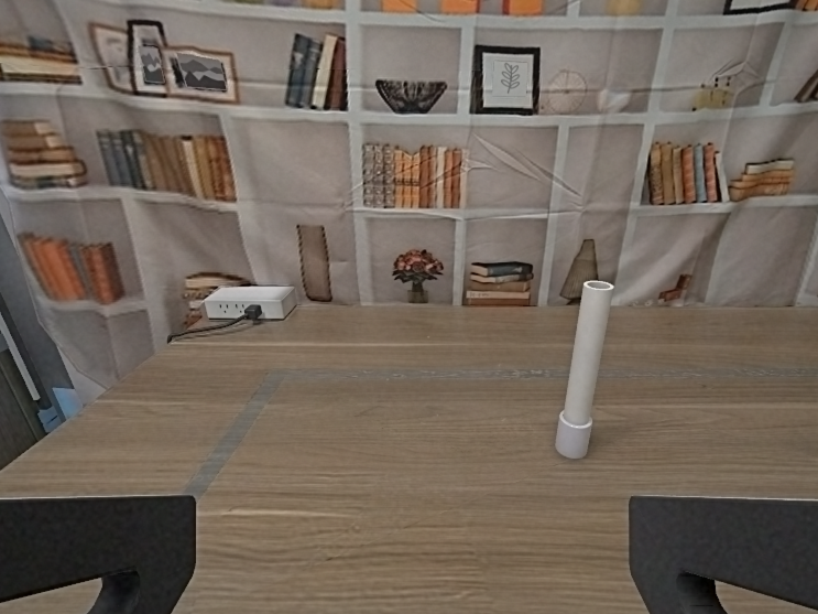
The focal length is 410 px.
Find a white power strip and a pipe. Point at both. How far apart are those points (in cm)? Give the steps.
White power strip: at (233, 301), depth ~ 76.6 cm
Pipe: at (589, 315), depth ~ 37.9 cm
Offset across the image ~ 51.2 cm
Depth offset = 76.6 - 37.9 = 38.7 cm
Straight-line distance = sqrt(offset across the image**2 + depth offset**2) = sqrt(51.2**2 + 38.7**2) = 64.2 cm
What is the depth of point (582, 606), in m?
0.30
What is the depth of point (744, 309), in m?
0.82
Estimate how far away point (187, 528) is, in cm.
7.3
